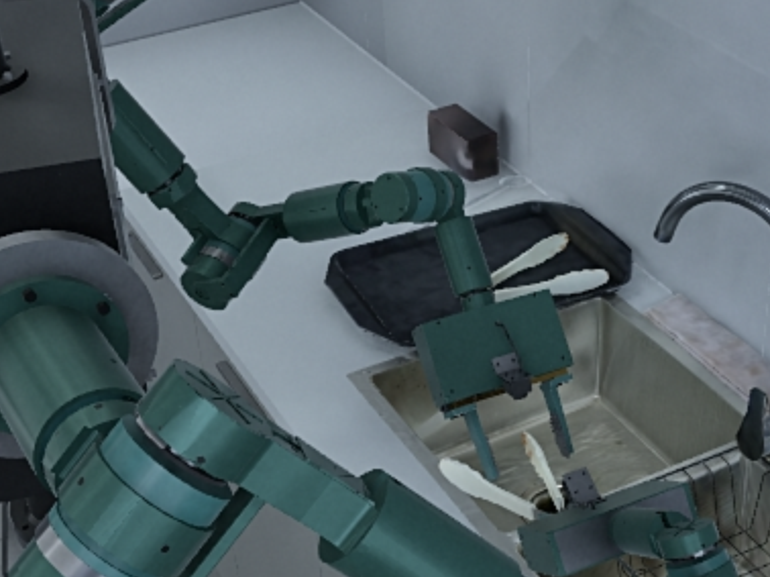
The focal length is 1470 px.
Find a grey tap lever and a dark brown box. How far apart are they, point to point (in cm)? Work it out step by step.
Grey tap lever: at (756, 445), depth ~ 174.4 cm
Dark brown box: at (469, 139), depth ~ 235.7 cm
Difference in the image plane ~ 56.9 cm
Depth difference = 235.7 - 174.4 = 61.3 cm
Straight-line distance = sqrt(difference in the image plane**2 + depth difference**2) = sqrt(56.9**2 + 61.3**2) = 83.6 cm
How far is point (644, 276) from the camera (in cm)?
215.5
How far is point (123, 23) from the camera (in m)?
2.892
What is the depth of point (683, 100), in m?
1.940
